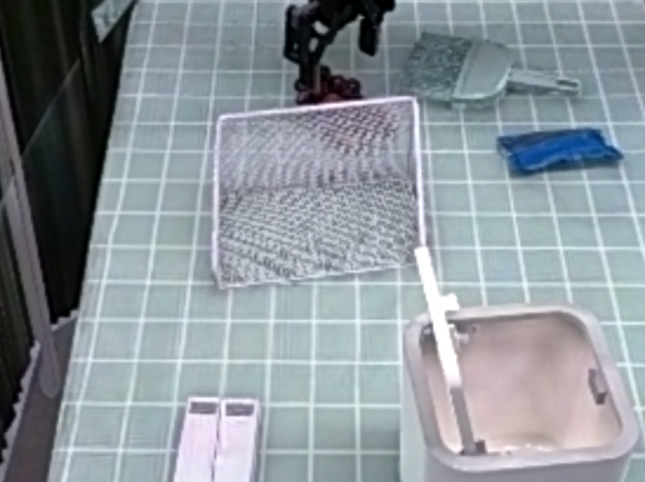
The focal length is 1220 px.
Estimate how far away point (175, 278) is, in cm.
113.5
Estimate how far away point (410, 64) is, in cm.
136.7
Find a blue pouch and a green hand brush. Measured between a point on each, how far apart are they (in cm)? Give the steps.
Blue pouch: at (549, 149), depth ≈ 123.2 cm
Green hand brush: at (474, 71), depth ≈ 134.4 cm
Difference in the image plane ≈ 11.0 cm
Depth difference = 134.4 − 123.2 = 11.2 cm
Total distance = √(difference in the image plane² + depth difference²) = √(11.0² + 11.2²) = 15.7 cm
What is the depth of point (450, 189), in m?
1.221
